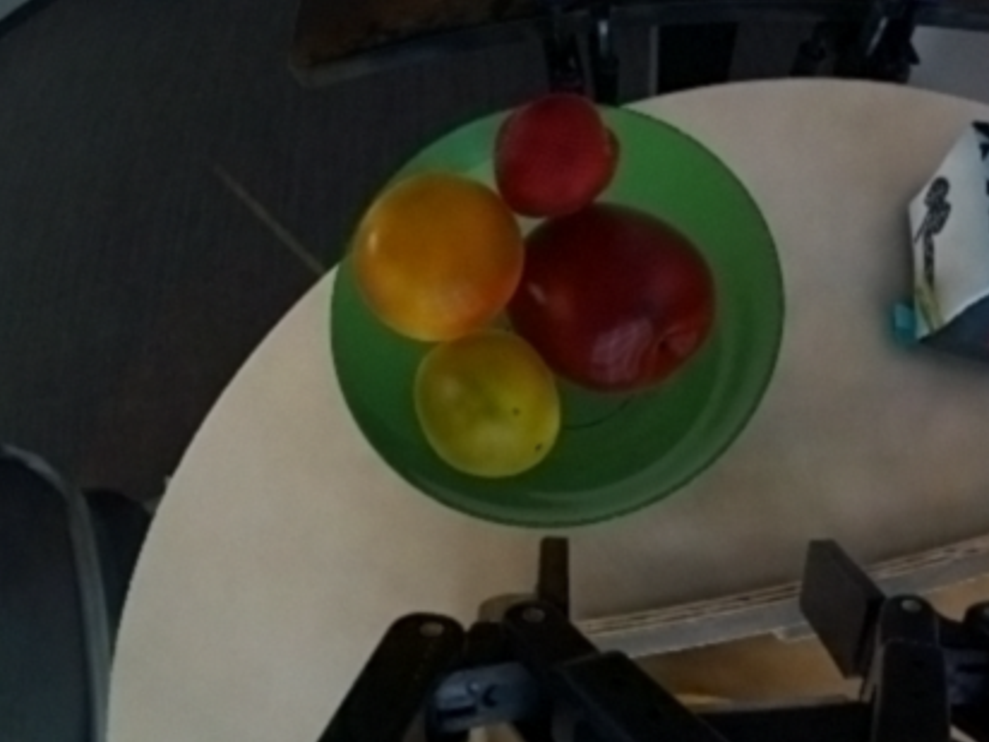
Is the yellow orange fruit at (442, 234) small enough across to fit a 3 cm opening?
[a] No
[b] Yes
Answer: a
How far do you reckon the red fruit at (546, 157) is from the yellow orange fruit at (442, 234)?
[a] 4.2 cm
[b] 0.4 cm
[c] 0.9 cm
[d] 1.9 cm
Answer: a
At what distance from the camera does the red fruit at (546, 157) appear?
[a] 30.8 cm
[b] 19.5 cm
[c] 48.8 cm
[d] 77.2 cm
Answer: b
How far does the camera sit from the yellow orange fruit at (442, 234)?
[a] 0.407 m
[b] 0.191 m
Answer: b
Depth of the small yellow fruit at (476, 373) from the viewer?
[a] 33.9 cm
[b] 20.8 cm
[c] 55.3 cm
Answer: b
